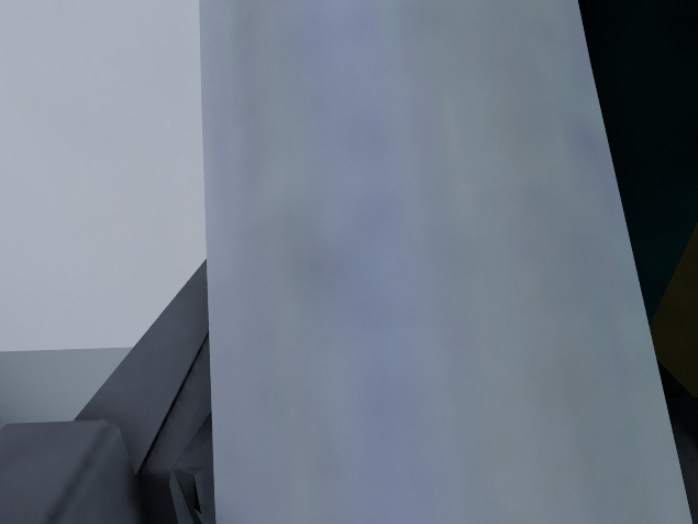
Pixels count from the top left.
What's the camera's distance to pixel [200, 421]?

Around 1.6 in.

Length of the straight line joining pixel [114, 501] and pixel [552, 215]?

Best guess: 1.2 in.

Find the real distance, not the image one, between pixel [572, 276] and pixel [298, 424].

Straight line: 0.6 in.

Find the distance between pixel [401, 171] and pixel [584, 283].

The distance is about 0.4 in.

please estimate depth for pixel [584, 283]

0.9 in.

